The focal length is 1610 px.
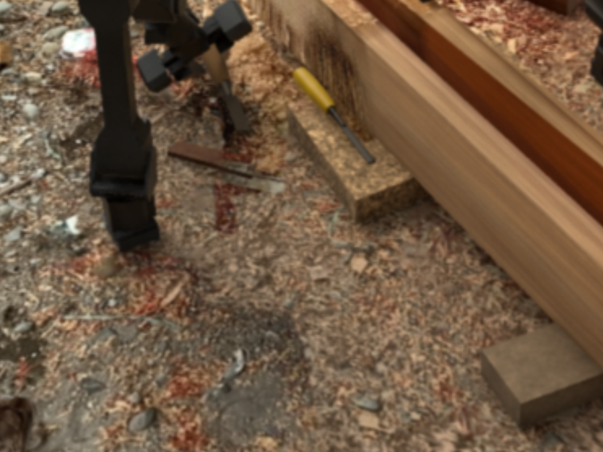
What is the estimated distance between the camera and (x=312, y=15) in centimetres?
239.9

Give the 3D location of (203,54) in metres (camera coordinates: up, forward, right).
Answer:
(0.272, 2.545, -0.155)

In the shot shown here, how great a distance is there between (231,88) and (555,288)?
0.70 meters

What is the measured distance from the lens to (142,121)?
2.20 metres

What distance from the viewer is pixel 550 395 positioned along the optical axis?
1.97 metres

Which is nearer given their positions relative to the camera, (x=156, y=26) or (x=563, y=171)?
(x=563, y=171)

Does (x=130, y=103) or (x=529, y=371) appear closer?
(x=529, y=371)

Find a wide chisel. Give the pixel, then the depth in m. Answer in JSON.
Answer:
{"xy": [213, 64], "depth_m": 2.522}

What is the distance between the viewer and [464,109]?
2145 millimetres

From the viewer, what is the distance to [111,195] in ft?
7.26

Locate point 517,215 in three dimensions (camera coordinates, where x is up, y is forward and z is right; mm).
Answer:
(13, 2045, 274)

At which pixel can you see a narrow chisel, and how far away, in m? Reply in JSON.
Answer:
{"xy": [314, 88], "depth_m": 2.407}

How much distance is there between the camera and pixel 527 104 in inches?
84.52

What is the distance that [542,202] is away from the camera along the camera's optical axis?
2000mm

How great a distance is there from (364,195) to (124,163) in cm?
34.0

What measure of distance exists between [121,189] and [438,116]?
0.44 metres

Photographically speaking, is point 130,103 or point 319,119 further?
point 319,119

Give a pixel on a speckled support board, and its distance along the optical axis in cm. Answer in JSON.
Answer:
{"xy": [329, 142], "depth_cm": 234.9}

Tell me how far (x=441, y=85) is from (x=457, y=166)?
12.0cm

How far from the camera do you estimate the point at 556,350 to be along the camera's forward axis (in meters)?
2.02
